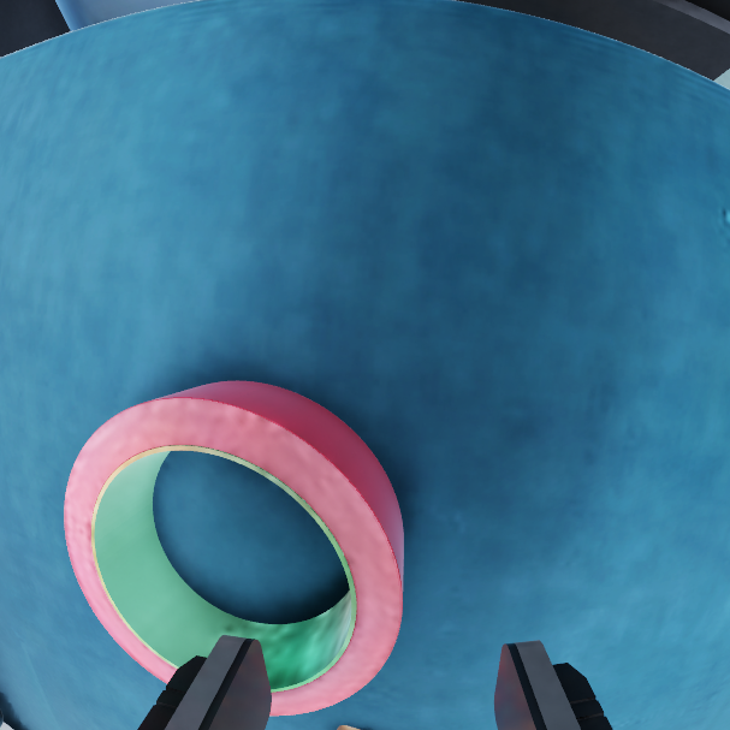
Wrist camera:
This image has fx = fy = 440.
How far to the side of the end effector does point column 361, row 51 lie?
left by 1.0 centimetres
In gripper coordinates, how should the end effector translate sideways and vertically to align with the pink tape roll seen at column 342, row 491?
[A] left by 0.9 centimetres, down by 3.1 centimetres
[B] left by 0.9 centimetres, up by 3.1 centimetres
[B]
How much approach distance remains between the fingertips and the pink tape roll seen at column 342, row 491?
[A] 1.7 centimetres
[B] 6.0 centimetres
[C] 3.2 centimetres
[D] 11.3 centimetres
[C]
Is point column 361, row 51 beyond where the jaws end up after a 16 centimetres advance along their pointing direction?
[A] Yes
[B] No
[B]
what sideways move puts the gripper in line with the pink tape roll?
left by 0.9 centimetres
